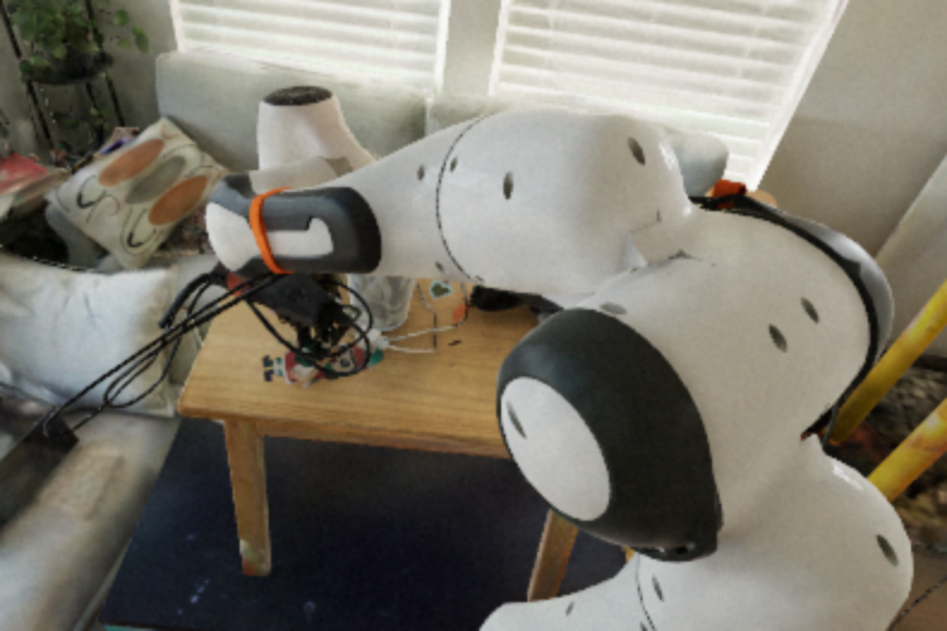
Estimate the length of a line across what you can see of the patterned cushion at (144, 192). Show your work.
Actual size ~ 28.5 cm
Opposite edges: (108, 156), (179, 227)
Apparent size = sqrt((179 - 108)**2 + (227 - 156)**2) = 100 px
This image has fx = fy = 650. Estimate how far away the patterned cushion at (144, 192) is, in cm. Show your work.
Distance = focal length * actual size / apparent size = 650 * 28.5 / 100 = 185.2 cm
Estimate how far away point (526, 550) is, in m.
1.289
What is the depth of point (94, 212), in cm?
173.3
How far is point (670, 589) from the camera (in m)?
0.335
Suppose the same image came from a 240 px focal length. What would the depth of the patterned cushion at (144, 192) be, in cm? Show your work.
Distance = focal length * actual size / apparent size = 240 * 28.5 / 100 = 68.4 cm
